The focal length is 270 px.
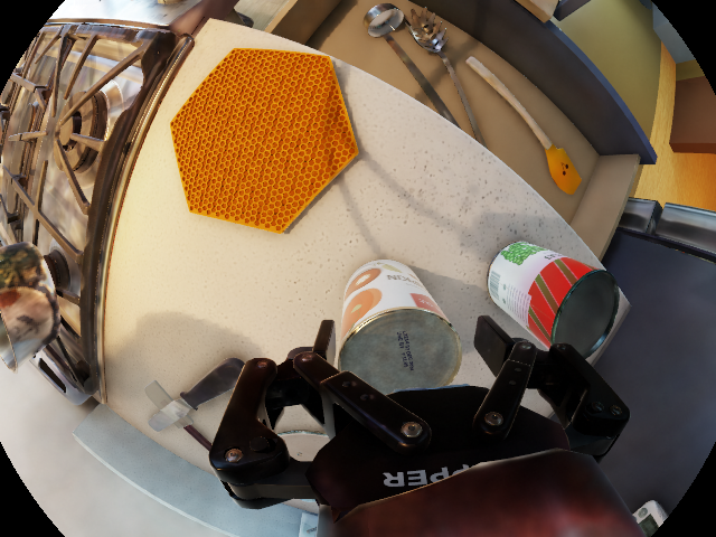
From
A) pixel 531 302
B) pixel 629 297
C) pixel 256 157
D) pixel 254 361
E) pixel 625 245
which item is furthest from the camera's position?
pixel 625 245

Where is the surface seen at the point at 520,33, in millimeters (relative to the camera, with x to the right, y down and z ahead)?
(252, -365, 258)

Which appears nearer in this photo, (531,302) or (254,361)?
(254,361)

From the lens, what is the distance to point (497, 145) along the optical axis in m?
0.392

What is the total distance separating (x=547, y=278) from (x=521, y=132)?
363 millimetres

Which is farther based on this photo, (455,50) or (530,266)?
(455,50)

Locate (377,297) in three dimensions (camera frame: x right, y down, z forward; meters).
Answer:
(0.012, 0.017, 0.162)

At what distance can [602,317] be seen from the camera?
15.0cm

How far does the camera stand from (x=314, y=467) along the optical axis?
0.062 m

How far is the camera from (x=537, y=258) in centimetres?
19.1

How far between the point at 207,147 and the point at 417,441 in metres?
0.265

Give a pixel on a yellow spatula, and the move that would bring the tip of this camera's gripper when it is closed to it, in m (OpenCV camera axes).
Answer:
(555, 160), offset (0.335, -0.234, 0.218)

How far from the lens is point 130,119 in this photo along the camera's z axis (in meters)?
0.176

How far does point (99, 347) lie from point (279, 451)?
1.393 feet

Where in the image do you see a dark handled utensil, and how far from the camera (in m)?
(201, 392), 0.270 m

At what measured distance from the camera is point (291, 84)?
19.9cm

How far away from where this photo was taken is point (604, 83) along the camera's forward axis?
0.229 meters

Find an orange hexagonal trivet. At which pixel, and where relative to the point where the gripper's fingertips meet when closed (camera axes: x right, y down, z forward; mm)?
(301, 132), offset (-77, -150, 42)

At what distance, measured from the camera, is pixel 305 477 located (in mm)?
61

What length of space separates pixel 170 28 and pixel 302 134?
19.9cm
